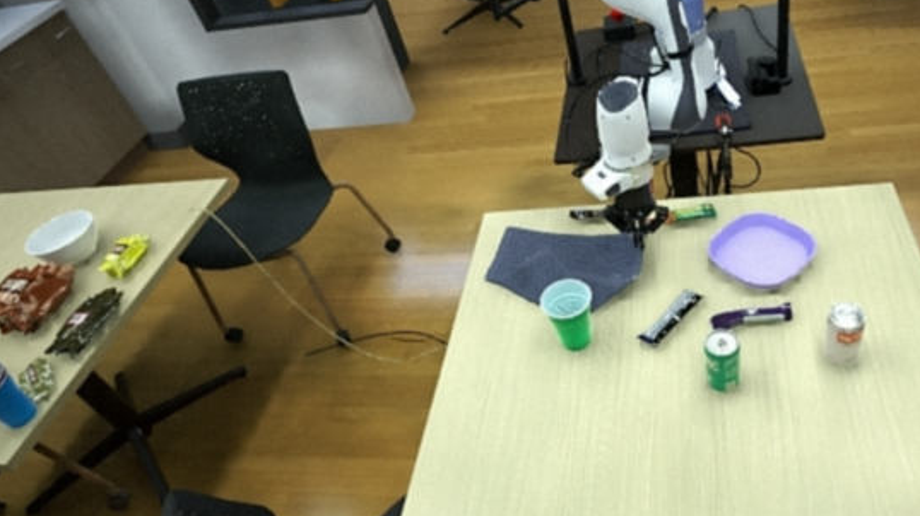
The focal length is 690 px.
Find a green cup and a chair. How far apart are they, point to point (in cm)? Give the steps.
Green cup: pixel (575, 334), depth ≈ 124.2 cm
Chair: pixel (257, 207), depth ≈ 245.0 cm
Offset in the image plane ≈ 113.3 cm
Depth offset = 245.0 − 124.2 = 120.8 cm
Total distance = √(offset in the image plane² + depth offset²) = √(113.3² + 120.8²) = 165.6 cm
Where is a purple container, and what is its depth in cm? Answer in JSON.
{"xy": [789, 246], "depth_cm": 137.4}
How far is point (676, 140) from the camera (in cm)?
152.7
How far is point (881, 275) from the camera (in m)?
1.282
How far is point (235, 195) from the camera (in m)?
2.508
